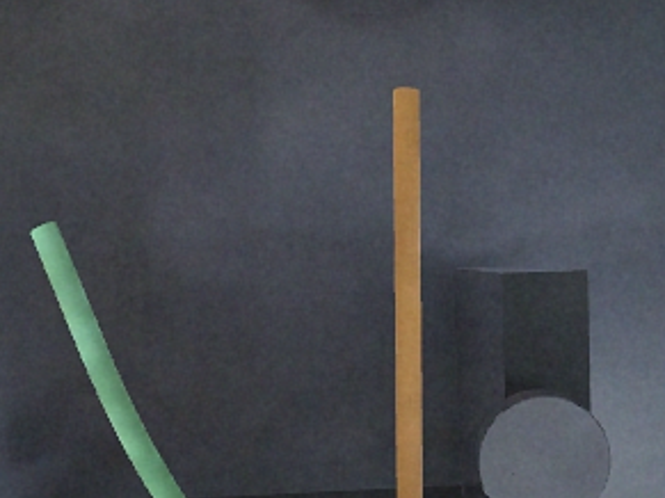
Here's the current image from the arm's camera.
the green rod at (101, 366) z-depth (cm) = 19.6
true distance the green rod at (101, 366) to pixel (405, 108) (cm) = 9.2
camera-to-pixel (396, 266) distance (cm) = 18.6
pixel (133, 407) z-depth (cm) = 19.7
